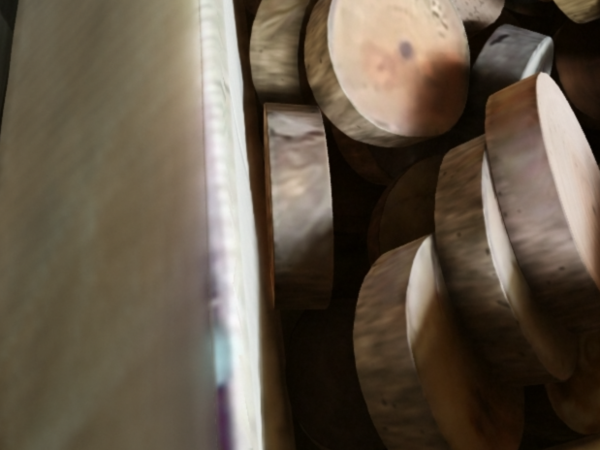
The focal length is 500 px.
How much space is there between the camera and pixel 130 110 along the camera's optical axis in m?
0.142

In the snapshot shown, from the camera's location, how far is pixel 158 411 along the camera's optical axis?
98 millimetres

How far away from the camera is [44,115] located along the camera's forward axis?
189 mm

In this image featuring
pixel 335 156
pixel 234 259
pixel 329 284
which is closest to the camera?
pixel 234 259

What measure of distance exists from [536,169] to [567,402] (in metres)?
0.089

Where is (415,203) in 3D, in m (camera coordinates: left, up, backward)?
(-0.043, 0.008, -0.177)

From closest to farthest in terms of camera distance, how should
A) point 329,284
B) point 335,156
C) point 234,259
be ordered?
1. point 234,259
2. point 329,284
3. point 335,156

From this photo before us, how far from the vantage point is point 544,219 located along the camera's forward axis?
0.402ft

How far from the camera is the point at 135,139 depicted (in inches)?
5.34

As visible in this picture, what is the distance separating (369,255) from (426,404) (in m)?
0.084

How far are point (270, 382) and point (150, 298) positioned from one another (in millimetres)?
43

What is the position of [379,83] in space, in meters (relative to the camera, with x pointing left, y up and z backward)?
(-0.027, 0.046, -0.159)

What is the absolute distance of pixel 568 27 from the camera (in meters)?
0.215

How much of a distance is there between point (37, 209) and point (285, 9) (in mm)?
102

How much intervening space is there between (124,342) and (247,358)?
0.033m

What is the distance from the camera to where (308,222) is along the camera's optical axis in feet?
0.490

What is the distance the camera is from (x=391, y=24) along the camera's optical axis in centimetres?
16.5

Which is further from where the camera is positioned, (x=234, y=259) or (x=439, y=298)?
(x=439, y=298)

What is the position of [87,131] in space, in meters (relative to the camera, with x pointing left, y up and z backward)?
(0.060, 0.028, -0.159)

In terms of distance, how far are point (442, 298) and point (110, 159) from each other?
94 millimetres

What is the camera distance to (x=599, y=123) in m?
0.217
